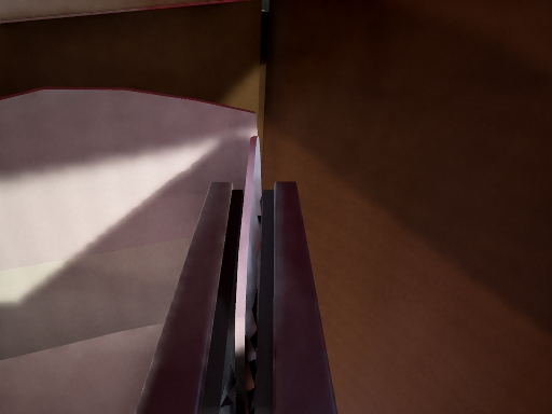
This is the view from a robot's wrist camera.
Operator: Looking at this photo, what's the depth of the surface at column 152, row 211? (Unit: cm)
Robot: About 10.3 centimeters from the camera.
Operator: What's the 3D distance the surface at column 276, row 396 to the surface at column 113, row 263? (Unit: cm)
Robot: It comes to 7.1 centimeters.
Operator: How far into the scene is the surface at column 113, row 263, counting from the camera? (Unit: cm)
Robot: I'd say 10.7 centimeters.
